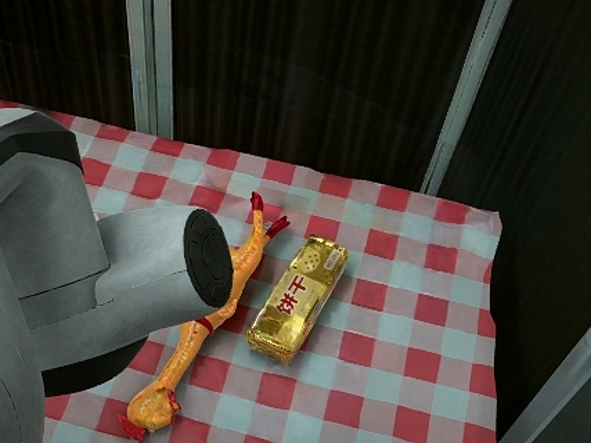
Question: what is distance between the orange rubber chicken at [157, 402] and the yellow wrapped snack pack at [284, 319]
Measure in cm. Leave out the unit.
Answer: 17.4

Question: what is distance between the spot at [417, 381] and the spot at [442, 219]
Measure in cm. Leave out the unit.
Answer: 24.9

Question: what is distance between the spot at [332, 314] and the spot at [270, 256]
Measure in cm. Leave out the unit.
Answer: 11.4

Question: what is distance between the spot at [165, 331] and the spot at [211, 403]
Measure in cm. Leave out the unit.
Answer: 10.8

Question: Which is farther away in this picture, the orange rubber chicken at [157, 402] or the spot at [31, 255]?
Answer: orange rubber chicken at [157, 402]

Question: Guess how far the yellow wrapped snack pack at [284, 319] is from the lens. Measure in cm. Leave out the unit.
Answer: 100.7

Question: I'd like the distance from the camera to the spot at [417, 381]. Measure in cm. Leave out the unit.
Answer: 102.8

